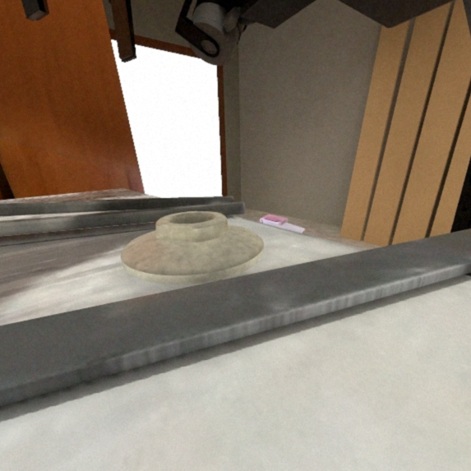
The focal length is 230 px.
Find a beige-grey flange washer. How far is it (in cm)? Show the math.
Position in the image: (182, 237)
Opposite edges: (124, 247), (263, 247)
Span in pixels = 263 - 124 = 139 px
Actual span ≈ 4.9 cm
Distance = focal length × actual span / span in pixels = 230 × 4.9 / 139 = 8.1 cm
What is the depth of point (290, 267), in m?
0.062
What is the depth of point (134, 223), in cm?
13.0
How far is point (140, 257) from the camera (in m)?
0.070
